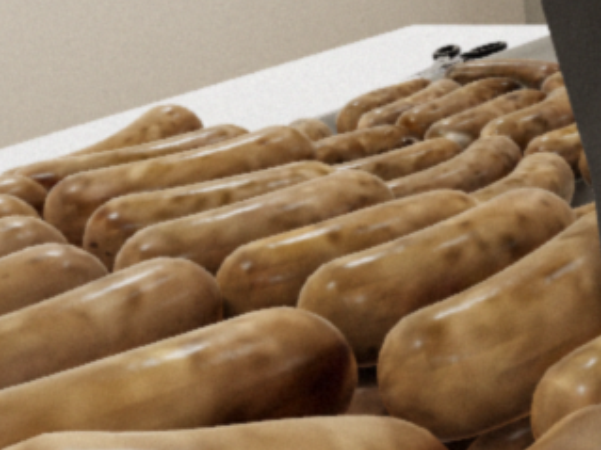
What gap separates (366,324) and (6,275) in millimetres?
96

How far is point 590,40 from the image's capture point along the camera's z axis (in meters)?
0.19

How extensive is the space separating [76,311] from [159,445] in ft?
0.28

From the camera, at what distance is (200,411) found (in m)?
0.17

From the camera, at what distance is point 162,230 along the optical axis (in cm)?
28.1

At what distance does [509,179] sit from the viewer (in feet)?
1.36

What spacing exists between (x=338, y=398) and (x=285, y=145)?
0.19 metres

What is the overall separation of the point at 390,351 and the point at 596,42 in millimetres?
81

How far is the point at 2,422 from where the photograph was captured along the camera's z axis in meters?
0.17

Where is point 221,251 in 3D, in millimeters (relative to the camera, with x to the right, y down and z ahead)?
(-23, 8, 276)

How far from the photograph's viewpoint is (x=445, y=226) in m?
0.24

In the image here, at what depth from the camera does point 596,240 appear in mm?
213

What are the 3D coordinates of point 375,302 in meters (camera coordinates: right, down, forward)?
(0.019, 0.019, 0.223)

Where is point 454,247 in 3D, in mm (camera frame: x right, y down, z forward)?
(41, 6, 233)

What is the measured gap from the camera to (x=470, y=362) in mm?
190

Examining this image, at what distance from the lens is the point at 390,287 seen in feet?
0.74
